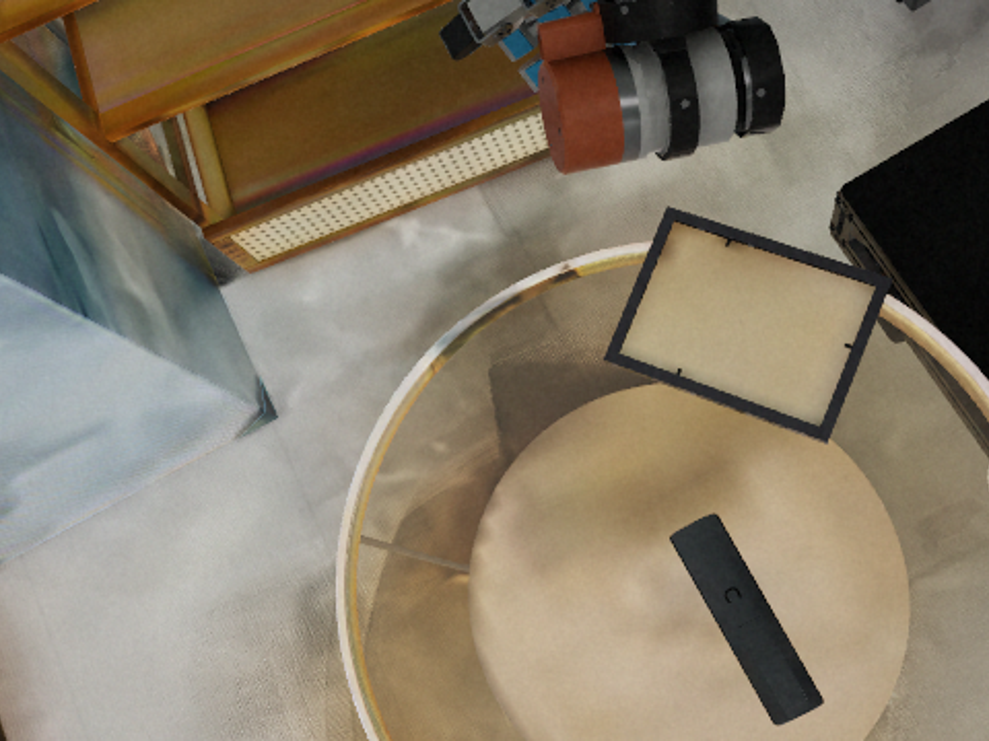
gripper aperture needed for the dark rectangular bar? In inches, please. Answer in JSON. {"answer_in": 1.8}
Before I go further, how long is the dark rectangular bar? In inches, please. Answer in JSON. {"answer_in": 7.0}
